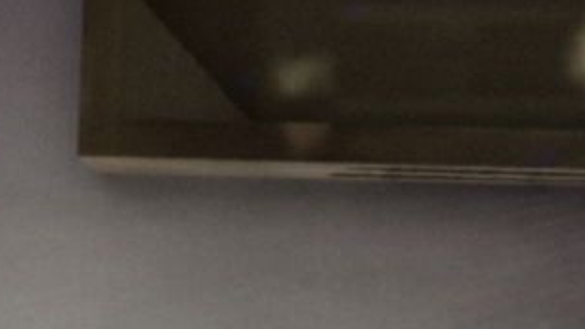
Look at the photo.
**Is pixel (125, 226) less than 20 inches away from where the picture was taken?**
Yes

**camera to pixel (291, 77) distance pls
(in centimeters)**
26.7 centimeters

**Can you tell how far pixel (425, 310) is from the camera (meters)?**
0.269 meters

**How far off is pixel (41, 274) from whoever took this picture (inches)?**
10.1 inches

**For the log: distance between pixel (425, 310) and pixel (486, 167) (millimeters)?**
62 millimeters

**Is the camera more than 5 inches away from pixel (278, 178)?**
Yes

